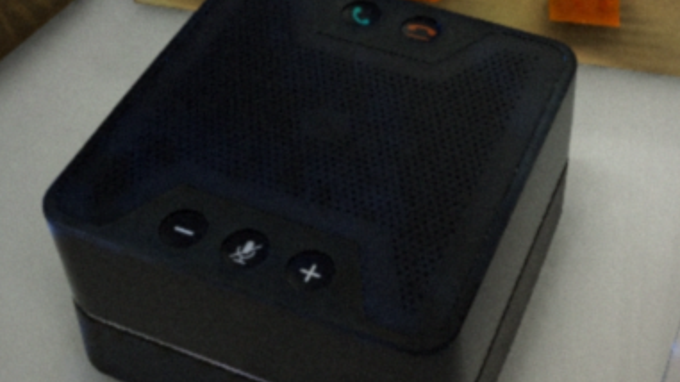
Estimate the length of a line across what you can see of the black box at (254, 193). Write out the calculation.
Physical size ≈ 13.6 cm
Endpoints: (80, 148), (540, 269)
Size in the image = √((540 − 80)² + (269 − 148)²) = 476 px
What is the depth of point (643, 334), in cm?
34.4
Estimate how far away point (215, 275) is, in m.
0.28
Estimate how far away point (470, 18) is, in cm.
34.2
